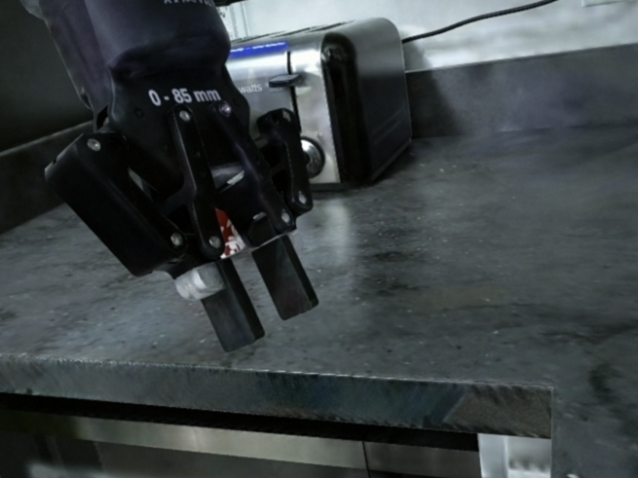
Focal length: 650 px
Question: The surface at (262, 104) nearer to the lens than the surface at (134, 342)? Answer in JSON.
Answer: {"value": false}

Question: Which has the lower depth value, the surface at (331, 277) or the surface at (521, 327)? Answer in JSON.
Answer: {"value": "surface at (521, 327)"}

Question: How far from the camera would you say the surface at (563, 330) is? In centimetres, please. Answer in JSON.
Answer: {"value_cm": 41.9}

Question: how far between the surface at (31, 404) and the surface at (563, 330)
In centimetres, please. Answer in JSON.
Answer: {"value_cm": 61.9}

